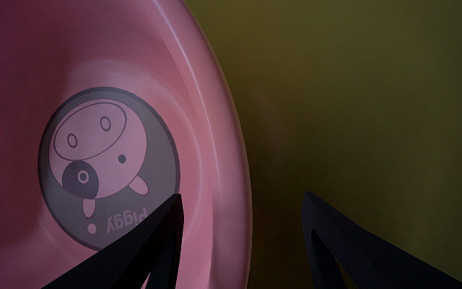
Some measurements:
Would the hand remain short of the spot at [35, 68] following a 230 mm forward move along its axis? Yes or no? no
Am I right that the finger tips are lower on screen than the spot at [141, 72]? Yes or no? Yes.
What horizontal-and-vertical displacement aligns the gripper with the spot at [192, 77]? Aligning the claw with the spot at [192, 77] in the gripper frame takes 20 mm to the left and 47 mm up.
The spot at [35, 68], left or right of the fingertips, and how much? Compared with the fingertips, the spot at [35, 68] sits off to the side by 192 mm to the left.
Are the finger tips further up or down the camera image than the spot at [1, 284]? The finger tips are further up in the camera image.
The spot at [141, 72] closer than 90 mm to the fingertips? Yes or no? no
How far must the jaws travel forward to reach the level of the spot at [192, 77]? To be level with the spot at [192, 77], the gripper must still advance 19 mm.
